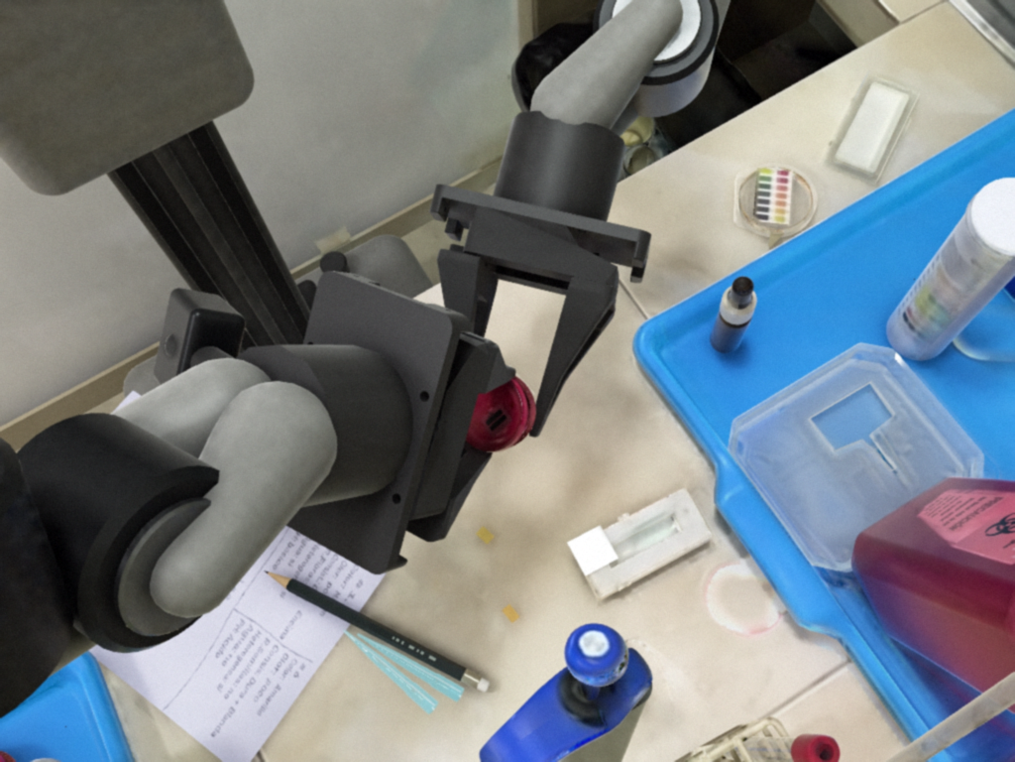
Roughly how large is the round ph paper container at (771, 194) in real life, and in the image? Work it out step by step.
Actual size ≈ 5.7 cm
Edges: (736, 177), (807, 223)
Size in pixels = √((807 − 736)² + (223 − 177)²) = 85 px
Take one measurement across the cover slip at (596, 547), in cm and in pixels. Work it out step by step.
Actual size ≈ 2.2 cm
Edges: (575, 559), (609, 541)
Size in pixels = √((609 − 575)² + (559 − 541)²) = 38 px
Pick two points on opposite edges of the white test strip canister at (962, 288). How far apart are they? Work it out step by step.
Actual size ≈ 3.8 cm
Edges: (927, 264), (986, 305)
Size in pixels = √((986 − 927)² + (305 − 264)²) = 72 px
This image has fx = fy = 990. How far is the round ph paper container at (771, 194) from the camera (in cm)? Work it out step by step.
Depth = focal length × actual size / size in pixels = 990 × 5.7 / 85 = 66.4 cm
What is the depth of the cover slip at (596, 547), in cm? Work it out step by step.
Depth = focal length × actual size / size in pixels = 990 × 2.2 / 38 = 57.3 cm
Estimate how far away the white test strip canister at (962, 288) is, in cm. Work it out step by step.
Depth = focal length × actual size / size in pixels = 990 × 3.8 / 72 = 52.2 cm
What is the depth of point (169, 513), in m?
0.27
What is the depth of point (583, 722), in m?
0.33
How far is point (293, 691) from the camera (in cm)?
56.8
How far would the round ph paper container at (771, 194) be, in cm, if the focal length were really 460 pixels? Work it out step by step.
Depth = focal length × actual size / size in pixels = 460 × 5.7 / 85 = 30.8 cm
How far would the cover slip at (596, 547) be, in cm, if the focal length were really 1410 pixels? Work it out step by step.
Depth = focal length × actual size / size in pixels = 1410 × 2.2 / 38 = 81.6 cm
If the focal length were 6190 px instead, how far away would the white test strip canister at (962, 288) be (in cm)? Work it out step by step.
Depth = focal length × actual size / size in pixels = 6190 × 3.8 / 72 = 326.7 cm
